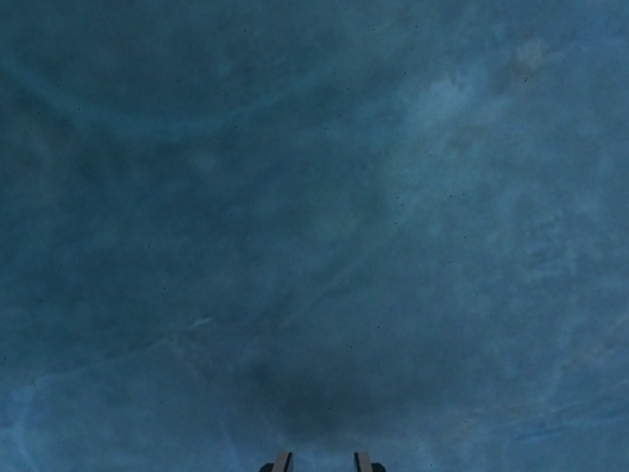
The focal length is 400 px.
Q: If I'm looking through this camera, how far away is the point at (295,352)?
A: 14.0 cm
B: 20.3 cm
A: B
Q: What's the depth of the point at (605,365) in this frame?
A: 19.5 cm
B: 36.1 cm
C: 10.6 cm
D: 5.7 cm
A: A
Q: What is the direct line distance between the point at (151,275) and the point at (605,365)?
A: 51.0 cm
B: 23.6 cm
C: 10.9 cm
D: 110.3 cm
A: B
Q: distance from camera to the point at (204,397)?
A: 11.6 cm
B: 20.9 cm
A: B
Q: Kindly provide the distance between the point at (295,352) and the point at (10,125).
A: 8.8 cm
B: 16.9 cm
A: B
